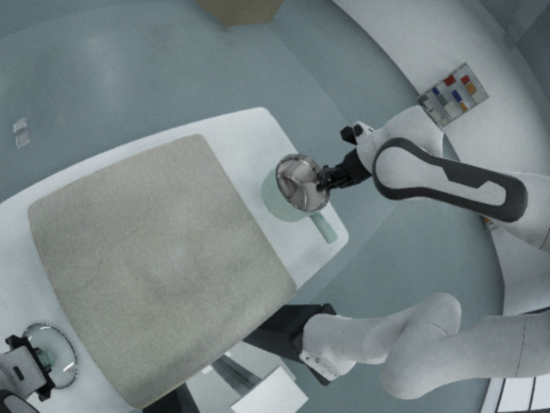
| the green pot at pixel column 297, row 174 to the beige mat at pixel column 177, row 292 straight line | 44.1cm |
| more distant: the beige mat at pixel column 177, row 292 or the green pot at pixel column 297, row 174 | the green pot |
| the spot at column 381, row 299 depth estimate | 188.6cm |
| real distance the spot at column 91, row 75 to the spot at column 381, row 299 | 309.7cm |
